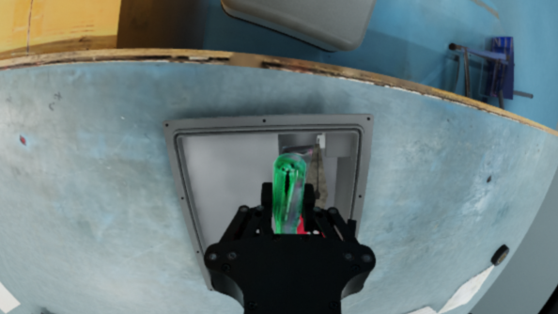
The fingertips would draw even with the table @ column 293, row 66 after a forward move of 3.1 inches.
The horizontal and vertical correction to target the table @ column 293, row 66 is 0.2 inches right and 3.0 inches up.
